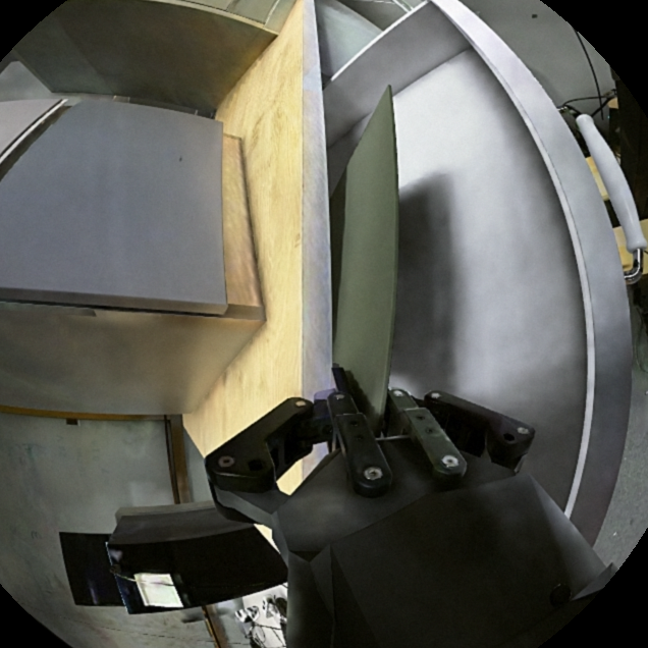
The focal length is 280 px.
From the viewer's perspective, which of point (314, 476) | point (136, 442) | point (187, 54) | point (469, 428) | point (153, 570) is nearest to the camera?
point (314, 476)

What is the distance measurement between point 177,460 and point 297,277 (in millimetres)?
1059

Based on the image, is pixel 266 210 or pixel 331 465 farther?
pixel 266 210

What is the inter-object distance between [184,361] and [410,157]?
36.8cm

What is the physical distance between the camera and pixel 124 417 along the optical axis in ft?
2.639

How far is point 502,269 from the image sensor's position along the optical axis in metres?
0.209

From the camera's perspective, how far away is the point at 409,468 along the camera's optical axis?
0.081 m

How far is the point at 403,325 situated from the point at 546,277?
6.38 inches

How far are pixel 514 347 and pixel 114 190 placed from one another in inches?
15.48

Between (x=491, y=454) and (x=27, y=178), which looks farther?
(x=27, y=178)

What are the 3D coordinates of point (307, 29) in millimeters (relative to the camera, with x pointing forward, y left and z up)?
(261, 14, 477)

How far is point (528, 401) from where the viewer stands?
0.597ft

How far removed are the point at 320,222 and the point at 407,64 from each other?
0.939ft

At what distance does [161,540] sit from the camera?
345mm

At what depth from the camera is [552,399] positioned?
0.164m

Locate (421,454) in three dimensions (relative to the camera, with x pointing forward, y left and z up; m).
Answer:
(0.083, -0.034, -0.044)

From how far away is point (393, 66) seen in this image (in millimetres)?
248

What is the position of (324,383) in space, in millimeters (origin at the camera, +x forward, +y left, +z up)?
(210, -1, -46)

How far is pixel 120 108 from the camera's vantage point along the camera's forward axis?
9.58 inches

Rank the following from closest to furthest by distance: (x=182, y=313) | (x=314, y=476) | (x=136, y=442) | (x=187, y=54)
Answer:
1. (x=314, y=476)
2. (x=182, y=313)
3. (x=187, y=54)
4. (x=136, y=442)

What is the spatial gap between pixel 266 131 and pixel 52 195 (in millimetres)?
274

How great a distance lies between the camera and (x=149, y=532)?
39.2cm

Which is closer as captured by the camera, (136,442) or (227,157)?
(227,157)
